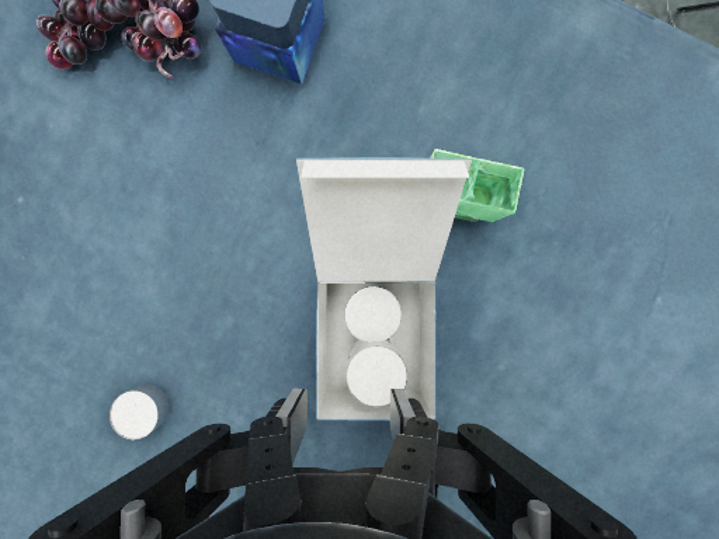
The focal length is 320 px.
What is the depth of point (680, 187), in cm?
26.8
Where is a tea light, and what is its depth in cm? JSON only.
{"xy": [368, 372], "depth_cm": 19.8}
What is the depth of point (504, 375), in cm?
26.4
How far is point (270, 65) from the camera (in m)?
0.255
